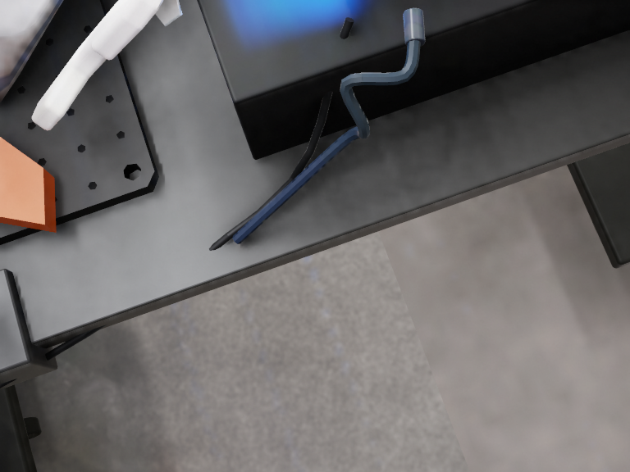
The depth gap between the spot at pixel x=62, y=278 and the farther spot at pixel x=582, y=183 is 66 centimetres.
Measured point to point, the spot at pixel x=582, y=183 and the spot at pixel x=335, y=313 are 39 centimetres apart.
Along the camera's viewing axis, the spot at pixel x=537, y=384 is 122 centimetres out.
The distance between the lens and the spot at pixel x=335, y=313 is 126 centimetres.
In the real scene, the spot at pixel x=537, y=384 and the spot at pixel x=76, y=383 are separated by 66 centimetres, point to point.
